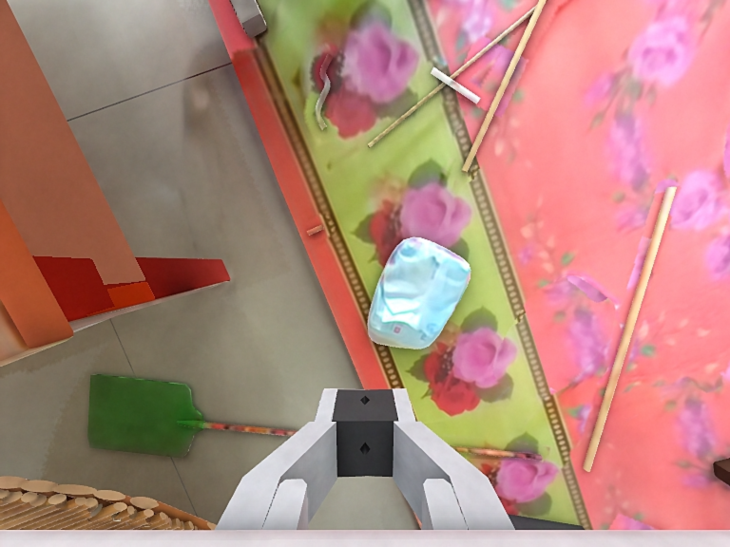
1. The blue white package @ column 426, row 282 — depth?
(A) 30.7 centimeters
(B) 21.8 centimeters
(A)
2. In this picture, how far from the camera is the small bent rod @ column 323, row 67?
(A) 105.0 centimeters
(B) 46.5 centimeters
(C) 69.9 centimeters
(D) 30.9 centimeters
(D)
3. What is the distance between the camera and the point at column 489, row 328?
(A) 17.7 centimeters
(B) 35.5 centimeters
(B)
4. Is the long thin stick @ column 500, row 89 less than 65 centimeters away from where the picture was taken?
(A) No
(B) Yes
(B)
